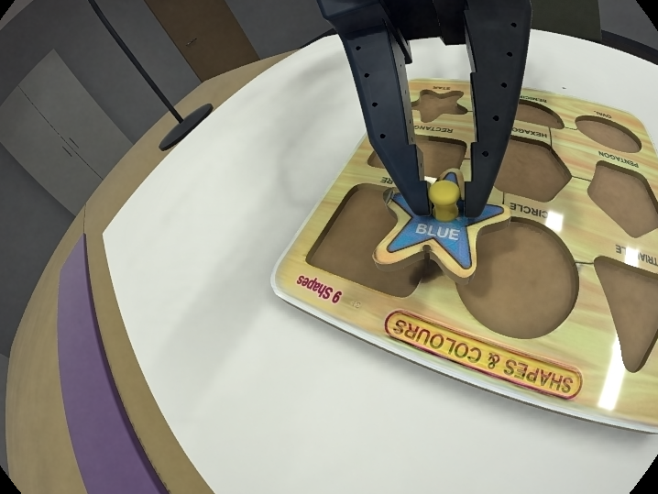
Operator: Pick the nearer of the spot at pixel (509, 249) and the spot at pixel (362, 45). Reply in plain English.
Robot: Between the spot at pixel (362, 45) and the spot at pixel (509, 249), the nearer to the camera turns out to be the spot at pixel (362, 45).
Operator: How far from the camera would you say the spot at pixel (418, 7) is? Reply in plain English.
Robot: The camera's distance to the spot at pixel (418, 7) comes out to 5.9 centimeters.
Operator: Need the farther of the spot at pixel (389, 130) and the spot at pixel (339, 247) from the camera. Reply in plain English.
Robot: For the spot at pixel (389, 130) versus the spot at pixel (339, 247), the deeper object is the spot at pixel (339, 247).
Operator: Compute the depth of the spot at pixel (531, 131) in camera coordinates. Reply in plain English.
Robot: The camera is separated from the spot at pixel (531, 131) by 10.8 centimeters.
Operator: Depth estimate for the spot at pixel (590, 269), please. Reply in plain English.
Robot: The range from the camera to the spot at pixel (590, 269) is 6.6 centimeters.
Operator: Length of the straight line joining the spot at pixel (509, 249) and the spot at pixel (389, 130)? Reply in plain English.
Robot: The distance separating the spot at pixel (509, 249) and the spot at pixel (389, 130) is roughly 6.5 centimeters.
Operator: What's the 3D distance the spot at pixel (339, 247) to the spot at pixel (362, 45)? Reply in plain English.
Robot: A straight line from the spot at pixel (339, 247) to the spot at pixel (362, 45) would be 8.1 centimeters long.
